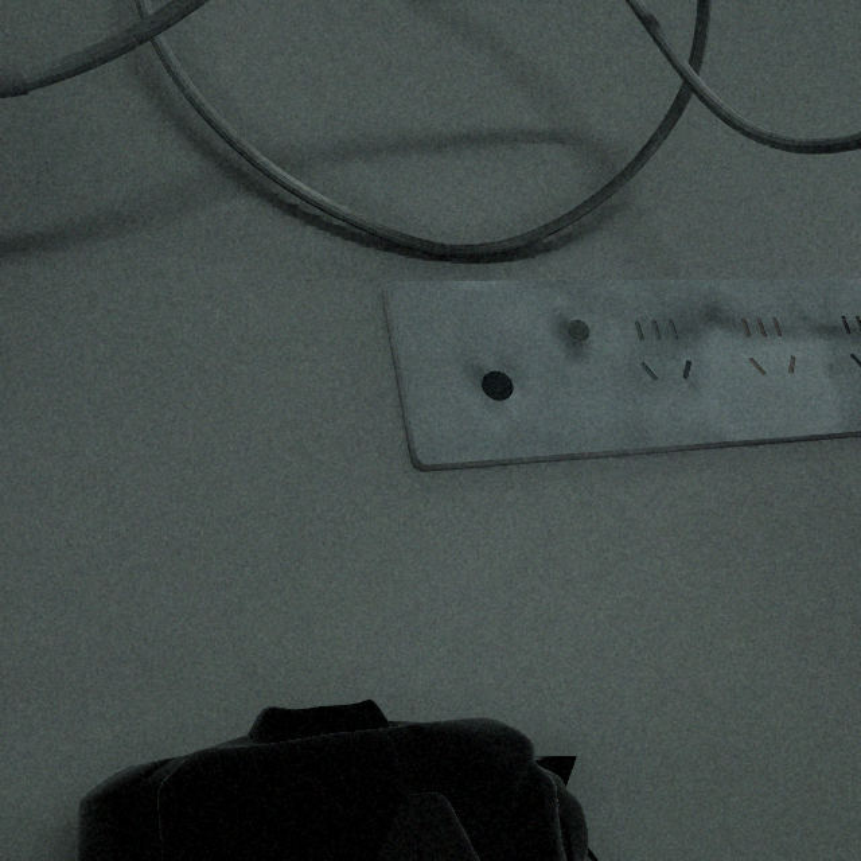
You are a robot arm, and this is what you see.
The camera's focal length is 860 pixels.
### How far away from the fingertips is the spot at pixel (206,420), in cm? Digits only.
14.6

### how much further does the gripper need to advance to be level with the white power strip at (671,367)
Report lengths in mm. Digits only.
181

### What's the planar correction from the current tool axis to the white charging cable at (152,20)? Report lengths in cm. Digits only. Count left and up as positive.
5.7, 10.2

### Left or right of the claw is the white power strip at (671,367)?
right

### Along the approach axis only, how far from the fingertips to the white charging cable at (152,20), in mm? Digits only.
123

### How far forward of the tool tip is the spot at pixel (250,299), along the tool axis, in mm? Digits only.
162

